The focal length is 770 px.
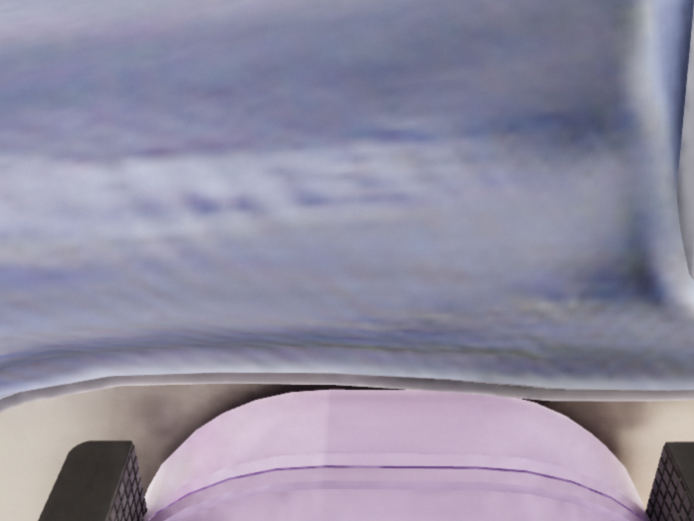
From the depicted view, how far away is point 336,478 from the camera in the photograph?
0.093 meters

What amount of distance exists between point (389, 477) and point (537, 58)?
0.179ft

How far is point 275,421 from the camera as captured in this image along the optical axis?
4.12 inches

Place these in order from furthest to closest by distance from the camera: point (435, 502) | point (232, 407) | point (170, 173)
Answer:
point (232, 407) → point (435, 502) → point (170, 173)

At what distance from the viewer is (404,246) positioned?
0.061 m

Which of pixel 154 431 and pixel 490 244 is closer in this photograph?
pixel 490 244

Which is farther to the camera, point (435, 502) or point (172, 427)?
point (172, 427)

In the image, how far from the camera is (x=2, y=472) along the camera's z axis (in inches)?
4.95

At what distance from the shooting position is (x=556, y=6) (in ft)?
0.202

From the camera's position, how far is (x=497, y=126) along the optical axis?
0.061m

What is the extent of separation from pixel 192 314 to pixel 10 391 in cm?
1.9

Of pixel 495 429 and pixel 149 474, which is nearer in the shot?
pixel 495 429

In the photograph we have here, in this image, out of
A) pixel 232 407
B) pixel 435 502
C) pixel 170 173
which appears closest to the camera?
pixel 170 173

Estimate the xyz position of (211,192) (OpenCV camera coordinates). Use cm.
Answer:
(-1.0, -0.5, 5.8)

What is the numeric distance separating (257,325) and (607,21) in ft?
0.123

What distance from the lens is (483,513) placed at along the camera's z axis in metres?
0.090

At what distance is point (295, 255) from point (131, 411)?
0.070m

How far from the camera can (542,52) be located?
61 millimetres

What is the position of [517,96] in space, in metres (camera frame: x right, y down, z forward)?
(0.014, -0.013, 0.061)

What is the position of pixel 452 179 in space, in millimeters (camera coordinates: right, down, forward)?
(8, -6, 61)

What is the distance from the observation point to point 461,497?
0.302 ft

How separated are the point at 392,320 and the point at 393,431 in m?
0.042
